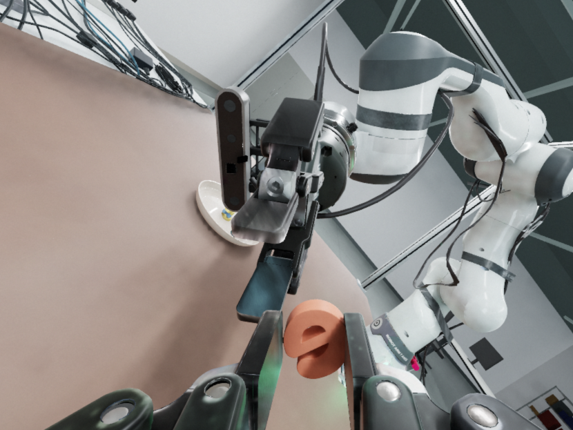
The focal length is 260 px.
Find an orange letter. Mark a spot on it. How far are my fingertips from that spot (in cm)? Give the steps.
Where the fingertips would meet: at (315, 340), depth ≈ 10.3 cm
Orange letter: at (321, 347), depth ≈ 10.5 cm
Ahead = object depth − fingertip depth = 10.5 − 10.3 = 0.2 cm
Right of the fingertips ≈ 0.2 cm
Down from the fingertips ≈ 0.4 cm
Total distance = √(ahead² + right² + down²) = √(0.2² + 0.2² + 0.4²) = 0.5 cm
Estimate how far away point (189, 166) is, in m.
0.68
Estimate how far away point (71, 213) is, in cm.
32.8
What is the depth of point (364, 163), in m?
0.34
